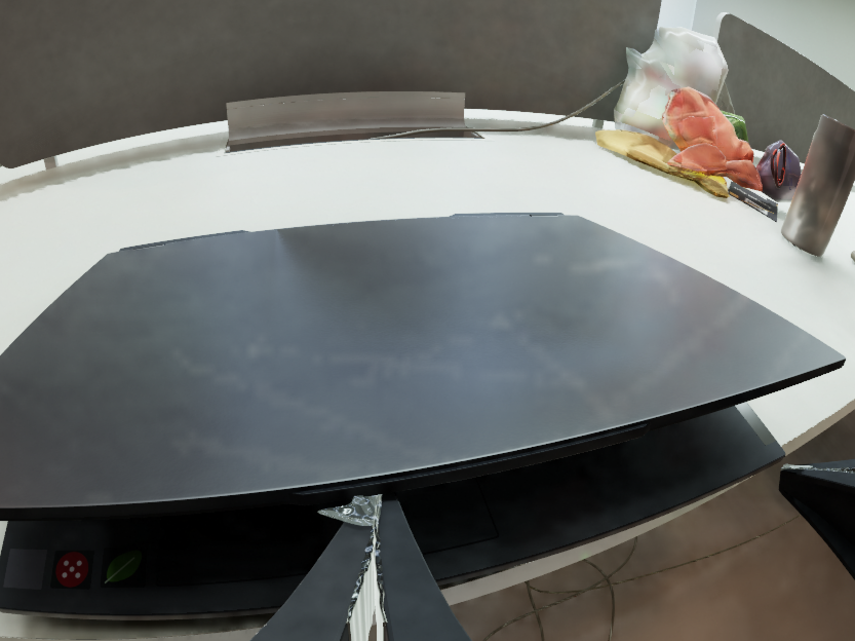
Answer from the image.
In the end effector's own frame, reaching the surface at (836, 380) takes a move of 0.33 meters right, 0.06 meters down and 0.13 meters forward.
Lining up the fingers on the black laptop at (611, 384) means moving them 0.07 meters right and 0.01 meters up.
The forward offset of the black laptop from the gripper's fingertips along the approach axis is 0.03 meters.
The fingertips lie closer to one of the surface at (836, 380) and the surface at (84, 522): the surface at (84, 522).
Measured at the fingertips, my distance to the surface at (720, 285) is 0.22 meters.
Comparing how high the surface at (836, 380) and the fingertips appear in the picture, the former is higher.
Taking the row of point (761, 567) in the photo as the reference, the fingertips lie above it.
